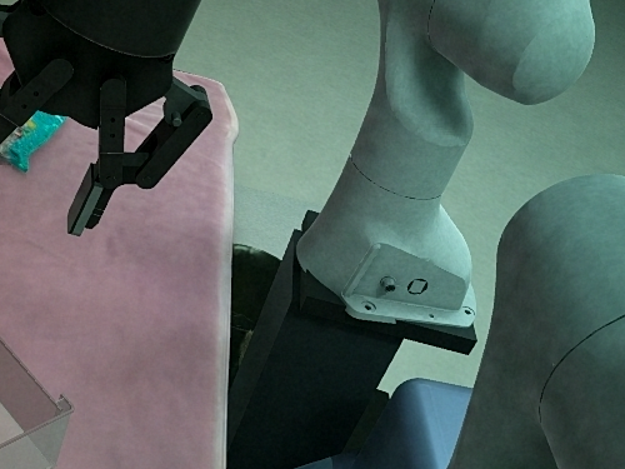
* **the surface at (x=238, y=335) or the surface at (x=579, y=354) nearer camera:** The surface at (x=579, y=354)
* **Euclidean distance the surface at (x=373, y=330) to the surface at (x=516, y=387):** 535 millimetres
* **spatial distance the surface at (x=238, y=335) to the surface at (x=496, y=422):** 1127 millimetres
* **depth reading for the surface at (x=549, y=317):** 363 millimetres
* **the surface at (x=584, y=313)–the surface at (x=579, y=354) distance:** 19 millimetres
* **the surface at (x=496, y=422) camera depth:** 399 millimetres
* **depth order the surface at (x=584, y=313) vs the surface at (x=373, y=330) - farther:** The surface at (x=373, y=330)
